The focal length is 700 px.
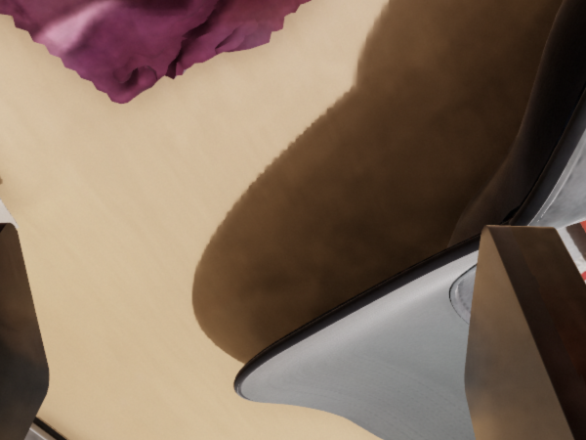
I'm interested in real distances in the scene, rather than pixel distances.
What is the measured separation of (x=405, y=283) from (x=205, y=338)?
4.24 inches

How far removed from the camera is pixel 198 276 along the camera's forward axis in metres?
0.215

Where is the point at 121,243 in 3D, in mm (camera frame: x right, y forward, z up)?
(-49, 205, -7)

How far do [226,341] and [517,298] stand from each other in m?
0.188

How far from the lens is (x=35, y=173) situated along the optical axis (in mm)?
187

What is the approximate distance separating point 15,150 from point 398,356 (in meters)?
0.130

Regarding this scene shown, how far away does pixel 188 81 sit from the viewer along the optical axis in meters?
0.169

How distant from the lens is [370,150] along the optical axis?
18.5cm

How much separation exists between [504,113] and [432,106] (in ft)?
0.063

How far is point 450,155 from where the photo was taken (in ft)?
0.612

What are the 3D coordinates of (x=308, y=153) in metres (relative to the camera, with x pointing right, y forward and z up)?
(0.004, 0.185, 0.018)

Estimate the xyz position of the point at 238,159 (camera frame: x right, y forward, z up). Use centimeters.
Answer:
(-1.4, 18.6, 1.6)

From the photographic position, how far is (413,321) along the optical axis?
203mm

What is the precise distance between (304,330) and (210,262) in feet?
0.182

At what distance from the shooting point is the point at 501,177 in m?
0.145

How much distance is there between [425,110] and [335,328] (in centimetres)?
5.9

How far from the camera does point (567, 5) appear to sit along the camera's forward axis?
0.413 feet

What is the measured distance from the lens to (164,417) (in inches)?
10.49
